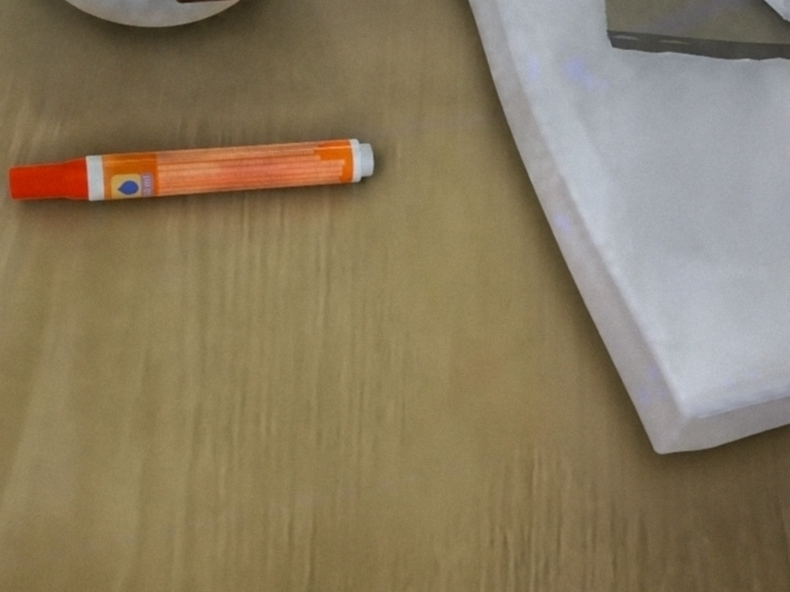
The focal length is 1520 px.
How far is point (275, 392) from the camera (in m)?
0.521
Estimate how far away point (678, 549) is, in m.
0.505
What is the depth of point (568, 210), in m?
0.531
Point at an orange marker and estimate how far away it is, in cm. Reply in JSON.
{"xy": [114, 182], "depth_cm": 54.2}
